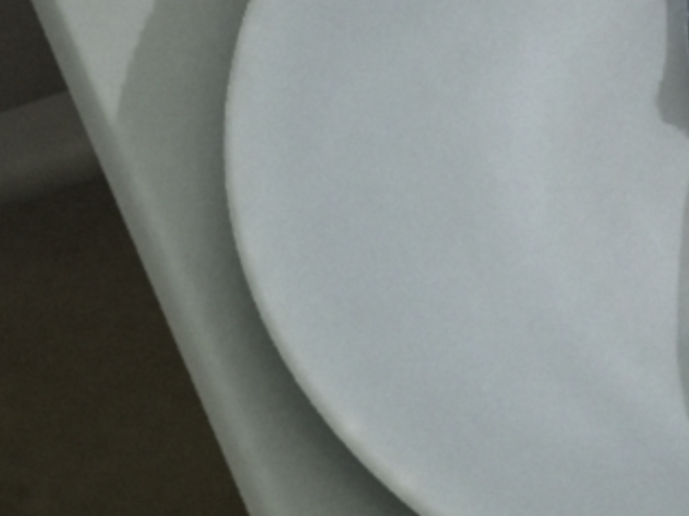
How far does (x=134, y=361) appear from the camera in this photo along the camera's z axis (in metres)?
1.56

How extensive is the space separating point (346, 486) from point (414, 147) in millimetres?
41

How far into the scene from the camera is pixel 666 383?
523 mm

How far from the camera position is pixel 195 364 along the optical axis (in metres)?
0.55

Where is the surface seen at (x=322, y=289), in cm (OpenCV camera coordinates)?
(-0.2, 0.3, 52.5)

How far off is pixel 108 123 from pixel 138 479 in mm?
963

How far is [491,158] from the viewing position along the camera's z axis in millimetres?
545

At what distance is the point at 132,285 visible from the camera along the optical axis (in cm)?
158.1

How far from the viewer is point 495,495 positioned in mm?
502

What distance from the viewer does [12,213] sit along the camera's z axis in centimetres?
161.0

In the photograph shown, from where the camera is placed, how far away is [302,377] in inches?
20.27

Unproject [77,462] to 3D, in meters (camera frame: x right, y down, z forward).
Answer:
(-0.082, 0.063, 1.533)

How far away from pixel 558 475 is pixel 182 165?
0.246ft

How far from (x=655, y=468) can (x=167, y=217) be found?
74 mm

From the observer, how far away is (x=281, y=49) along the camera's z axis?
1.803 ft

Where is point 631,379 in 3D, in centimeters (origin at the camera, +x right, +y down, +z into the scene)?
(3.0, 1.3, 52.2)

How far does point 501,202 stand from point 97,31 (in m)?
0.06
